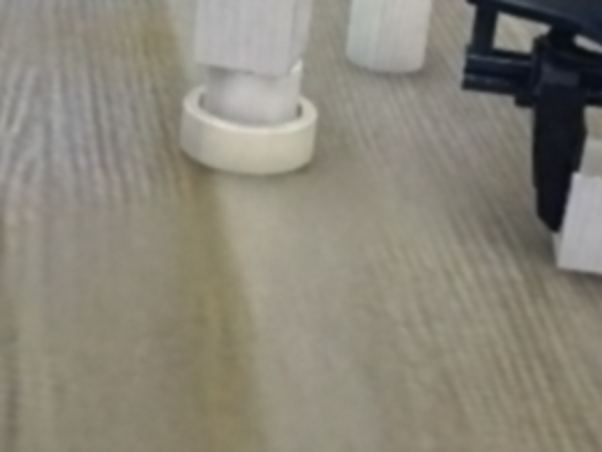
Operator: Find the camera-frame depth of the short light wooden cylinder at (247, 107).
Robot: 47.6 cm.
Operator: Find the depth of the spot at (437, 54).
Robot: 60.3 cm.
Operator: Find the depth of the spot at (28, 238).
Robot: 42.7 cm.
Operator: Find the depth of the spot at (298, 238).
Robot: 44.4 cm.
